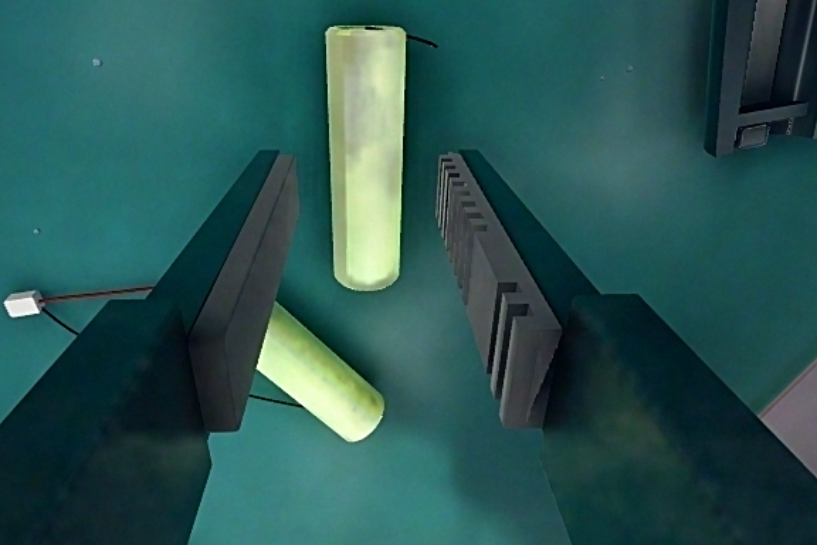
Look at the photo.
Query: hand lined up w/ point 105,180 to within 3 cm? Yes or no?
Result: no
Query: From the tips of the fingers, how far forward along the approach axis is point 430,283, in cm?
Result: Around 1.7 cm to go.
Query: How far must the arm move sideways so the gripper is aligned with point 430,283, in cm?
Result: Maybe 1.5 cm to the right.
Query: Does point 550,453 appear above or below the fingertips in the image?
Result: Point 550,453 appears below the fingertips in the image.
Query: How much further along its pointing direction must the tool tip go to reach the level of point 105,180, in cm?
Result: Approx. 1.7 cm.
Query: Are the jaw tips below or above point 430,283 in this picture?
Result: In the picture, the jaw tips are above point 430,283.
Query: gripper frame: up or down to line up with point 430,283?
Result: It's down in the gripper's frame.
